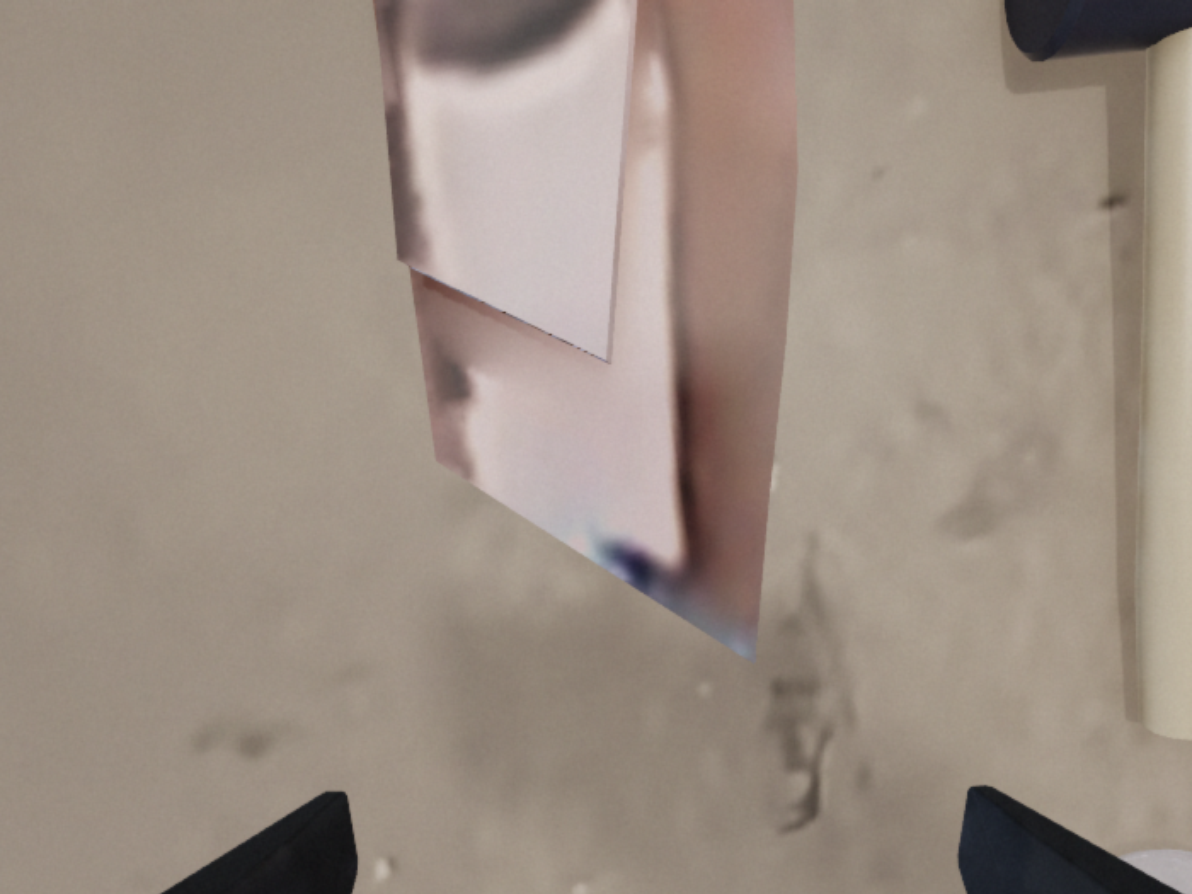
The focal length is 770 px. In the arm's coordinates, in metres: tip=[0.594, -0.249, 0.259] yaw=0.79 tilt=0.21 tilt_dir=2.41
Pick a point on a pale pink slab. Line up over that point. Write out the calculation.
Pale pink slab: pixel (547, 191)
Where the gripper would land: (652, 552)
Error right in the picture ~ -0.018 m
Error up in the picture ~ 0.095 m
Picture right, in the arm's axes = (cos(yaw), sin(yaw)) = (cos(0.79), sin(0.79)) = (0.704, 0.710)
Picture up, in the arm's axes = (-sin(yaw), cos(yaw)) = (-0.710, 0.704)
Move = error right * picture right + error up * picture up = -0.018 * (0.704, 0.710) + 0.095 * (-0.710, 0.704) = (-0.080, 0.054) m
Goal = tip + move = (0.594, -0.249) + (-0.080, 0.054) = (0.514, -0.195) m
Length of the move = sqrt((-0.080)**2 + 0.054**2) = 0.097 m
Lined up to begin with (within 0.02 m)? 0.097 >= 0.02, so no
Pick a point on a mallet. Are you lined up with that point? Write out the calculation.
Mallet: pixel (1172, 382)
Where the gripper would land: (652, 552)
Error right in the picture ~ 0.175 m
Error up in the picture ~ 0.062 m
Picture right, in the arm's axes = (cos(yaw), sin(yaw)) = (cos(0.79), sin(0.79)) = (0.704, 0.710)
Picture up, in the arm's axes = (-sin(yaw), cos(yaw)) = (-0.710, 0.704)
Move = error right * picture right + error up * picture up = 0.175 * (0.704, 0.710) + 0.062 * (-0.710, 0.704) = (0.079, 0.168) m
Goal = tip + move = (0.594, -0.249) + (0.079, 0.168) = (0.673, -0.081) m
Length of the move = sqrt(0.079**2 + 0.168**2) = 0.186 m
Lined up (within 0.02 m)? 0.186 >= 0.02, so no
